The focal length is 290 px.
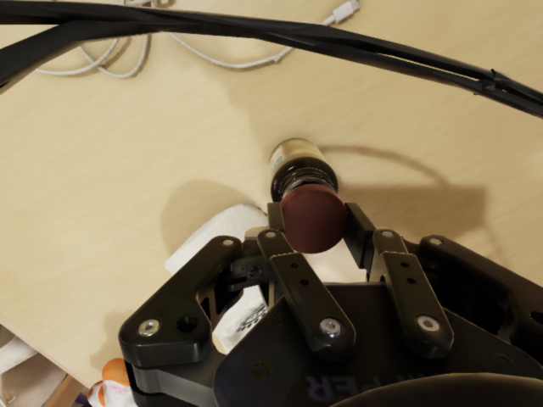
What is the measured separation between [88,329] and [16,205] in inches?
6.37

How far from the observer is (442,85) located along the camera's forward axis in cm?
23.3

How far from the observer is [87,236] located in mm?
281

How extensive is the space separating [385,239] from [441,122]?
17.8cm

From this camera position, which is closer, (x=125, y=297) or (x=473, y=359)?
(x=473, y=359)

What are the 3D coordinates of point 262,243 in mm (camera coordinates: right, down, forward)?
(-4, 17, 118)

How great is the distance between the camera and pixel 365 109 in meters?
0.239

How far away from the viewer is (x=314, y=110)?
0.781ft

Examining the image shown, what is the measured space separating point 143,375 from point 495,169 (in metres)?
0.316

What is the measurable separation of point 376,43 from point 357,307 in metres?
0.077

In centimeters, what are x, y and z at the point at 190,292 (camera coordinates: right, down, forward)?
(-2.5, 2.8, 9.0)

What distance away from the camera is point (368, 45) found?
80 millimetres

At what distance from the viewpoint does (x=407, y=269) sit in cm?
9.6

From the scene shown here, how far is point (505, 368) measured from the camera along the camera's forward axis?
0.070 metres

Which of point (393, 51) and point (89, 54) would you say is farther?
point (89, 54)

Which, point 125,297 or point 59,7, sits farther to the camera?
point 125,297

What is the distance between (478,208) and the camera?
0.924ft
